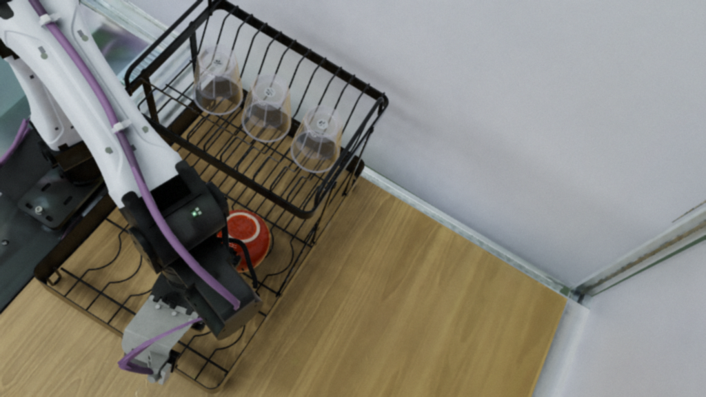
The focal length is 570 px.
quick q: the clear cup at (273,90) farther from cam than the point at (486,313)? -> No.
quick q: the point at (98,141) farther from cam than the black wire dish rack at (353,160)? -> No.
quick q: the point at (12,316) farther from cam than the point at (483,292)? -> No.
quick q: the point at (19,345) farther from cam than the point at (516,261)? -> No.
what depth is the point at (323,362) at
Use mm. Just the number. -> 818
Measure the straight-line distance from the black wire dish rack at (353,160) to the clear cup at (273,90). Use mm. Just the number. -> 256
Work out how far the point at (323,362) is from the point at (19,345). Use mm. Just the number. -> 408
